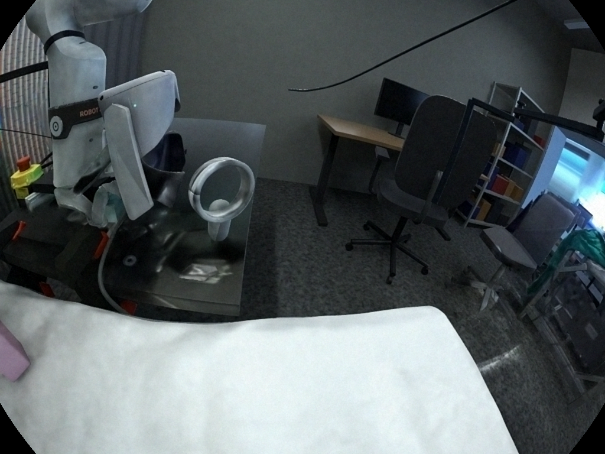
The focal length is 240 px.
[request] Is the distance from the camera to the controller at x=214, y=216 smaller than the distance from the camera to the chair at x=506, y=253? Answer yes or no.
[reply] yes
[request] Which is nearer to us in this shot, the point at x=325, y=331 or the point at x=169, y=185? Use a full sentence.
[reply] Of the two, the point at x=325, y=331 and the point at x=169, y=185, the one nearest the camera is the point at x=325, y=331.
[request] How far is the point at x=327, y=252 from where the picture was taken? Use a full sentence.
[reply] The point at x=327, y=252 lies at roughly 157.4 cm from the camera.
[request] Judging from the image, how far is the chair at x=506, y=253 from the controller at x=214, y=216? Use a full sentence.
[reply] The vector from the chair at x=506, y=253 to the controller at x=214, y=216 has a length of 153.2 cm.
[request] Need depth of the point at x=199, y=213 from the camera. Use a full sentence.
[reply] From where the picture was taken, the point at x=199, y=213 is about 23.9 cm away.
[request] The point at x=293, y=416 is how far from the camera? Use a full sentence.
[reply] Seen from the camera, the point at x=293, y=416 lies at a depth of 11.6 cm.
